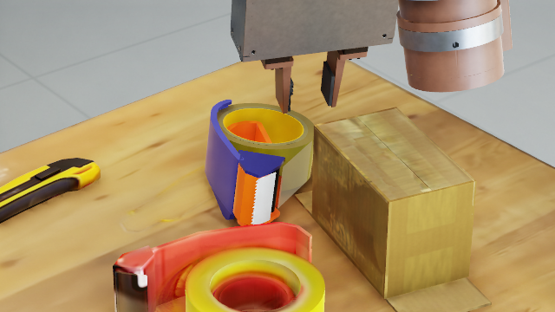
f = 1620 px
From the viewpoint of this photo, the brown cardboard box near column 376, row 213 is 4.4 feet away.
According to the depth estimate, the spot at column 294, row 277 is 4.4 feet from the camera.
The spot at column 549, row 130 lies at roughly 10.7 feet from the camera.
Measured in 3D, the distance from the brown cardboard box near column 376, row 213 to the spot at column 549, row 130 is 6.4 feet.
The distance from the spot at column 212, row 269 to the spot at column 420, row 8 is 1.2 feet.
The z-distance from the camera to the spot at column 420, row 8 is 3.5 feet.
